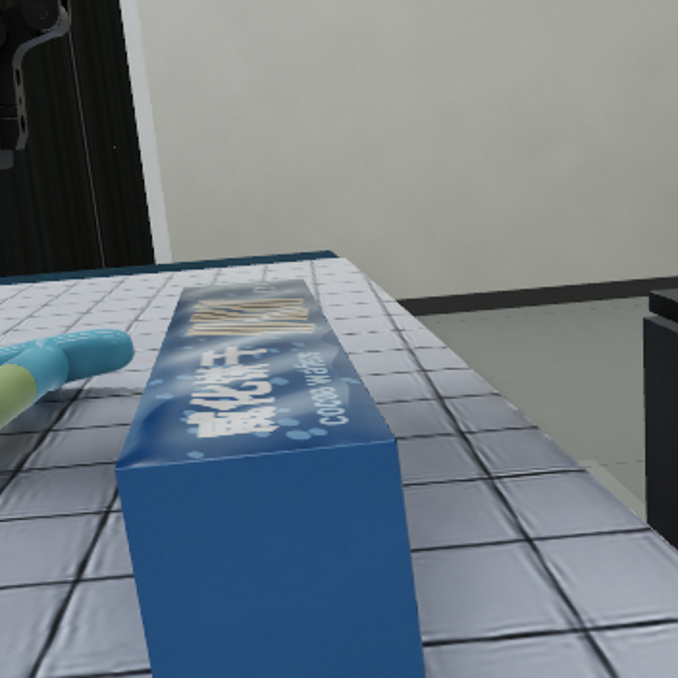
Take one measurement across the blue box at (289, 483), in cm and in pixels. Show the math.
Physical size ≈ 4.8 cm
Opposite edges: (121, 505), (400, 470)
Size in the image = √((400 − 121)² + (505 − 470)²) = 281 px
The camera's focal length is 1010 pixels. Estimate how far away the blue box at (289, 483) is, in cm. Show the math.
Distance from the camera = focal length × physical size / size in the image = 1010 × 4.8 / 281 = 17.3 cm
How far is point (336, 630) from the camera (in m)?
0.178
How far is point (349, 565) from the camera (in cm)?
17.6
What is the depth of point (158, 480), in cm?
16.9
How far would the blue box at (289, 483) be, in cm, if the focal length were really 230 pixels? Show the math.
Distance from the camera = focal length × physical size / size in the image = 230 × 4.8 / 281 = 3.9 cm
